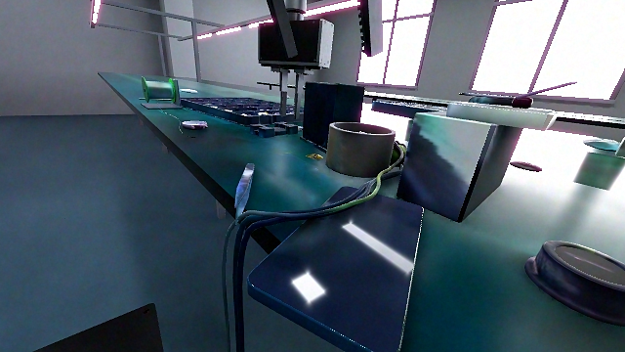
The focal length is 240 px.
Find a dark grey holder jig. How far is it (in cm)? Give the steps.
Location: (280, 126)
Edge pixels: (250, 131), (297, 127)
Size in pixels = sqrt((297 - 250)**2 + (131 - 127)**2) = 47 px
Physical size ~ 9.7 cm
Distance from the camera = focal length * physical size / size in pixels = 240 * 9.7 / 47 = 49.5 cm
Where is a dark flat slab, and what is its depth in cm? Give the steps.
Location: (328, 268)
Edge pixels: (266, 256), (411, 281)
Size in pixels = sqrt((411 - 266)**2 + (281 - 256)**2) = 147 px
Physical size ~ 8.2 cm
Distance from the camera = focal length * physical size / size in pixels = 240 * 8.2 / 147 = 13.4 cm
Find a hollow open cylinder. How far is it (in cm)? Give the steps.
Location: (358, 148)
Edge pixels: (327, 146), (391, 154)
Size in pixels = sqrt((391 - 327)**2 + (154 - 146)**2) = 64 px
Physical size ~ 8.1 cm
Distance from the camera = focal length * physical size / size in pixels = 240 * 8.1 / 64 = 30.4 cm
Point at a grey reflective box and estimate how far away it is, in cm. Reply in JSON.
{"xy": [476, 150], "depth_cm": 18.6}
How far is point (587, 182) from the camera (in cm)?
34.4
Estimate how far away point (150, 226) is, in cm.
138.0
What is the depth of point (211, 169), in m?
0.28
